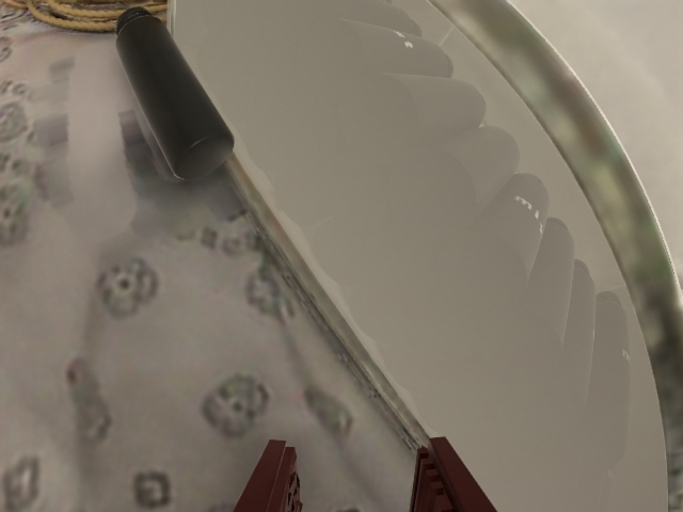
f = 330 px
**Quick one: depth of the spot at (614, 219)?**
approx. 3cm

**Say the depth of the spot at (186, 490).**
approx. 7cm

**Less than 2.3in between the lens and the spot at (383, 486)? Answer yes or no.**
no

